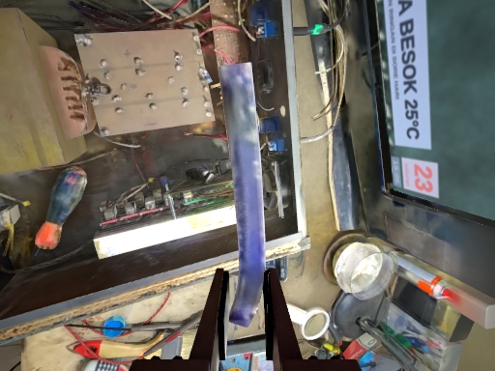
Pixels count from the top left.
<question>How far left/right, up/down and in/out from the fingertips is the paint brush @ (107,346)? Round it. Reply in plain English.</question>
<answer>To get to the paint brush @ (107,346): 22 centimeters to the left, 28 centimeters down and 20 centimeters forward.</answer>
